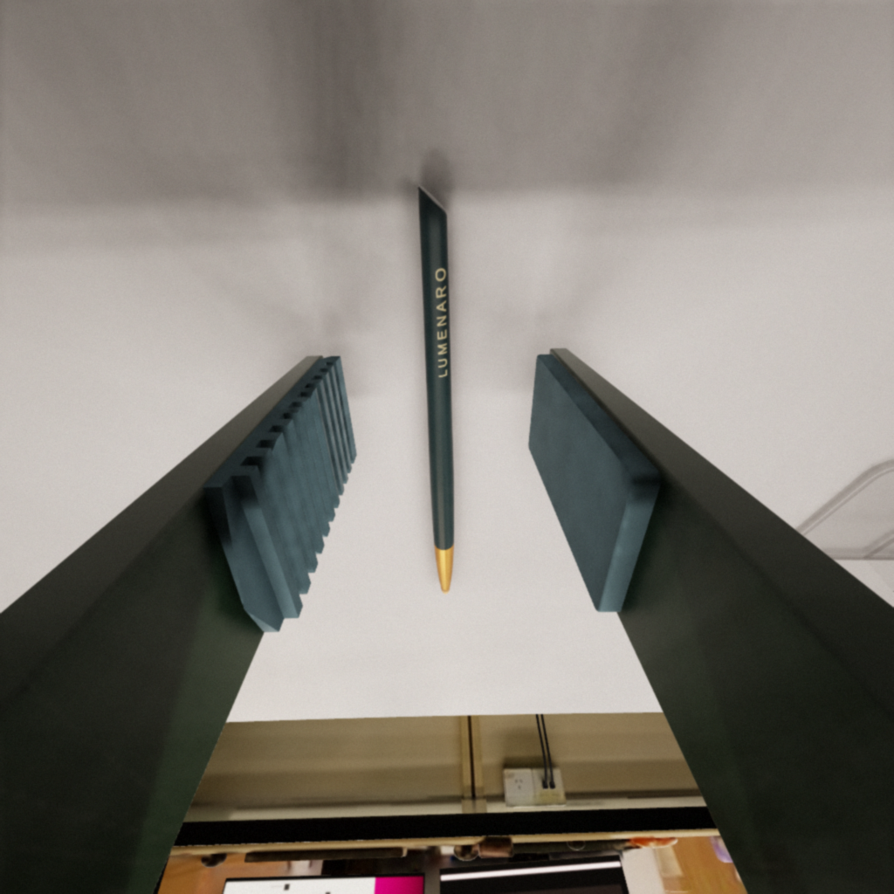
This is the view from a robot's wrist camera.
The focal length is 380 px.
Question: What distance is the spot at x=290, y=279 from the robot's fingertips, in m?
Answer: roughly 0.040 m

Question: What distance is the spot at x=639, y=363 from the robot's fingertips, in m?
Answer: roughly 0.052 m

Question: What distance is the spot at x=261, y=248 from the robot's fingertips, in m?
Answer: roughly 0.047 m

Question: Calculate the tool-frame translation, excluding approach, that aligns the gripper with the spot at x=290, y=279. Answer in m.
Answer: 0.030 m left, then 0.025 m up

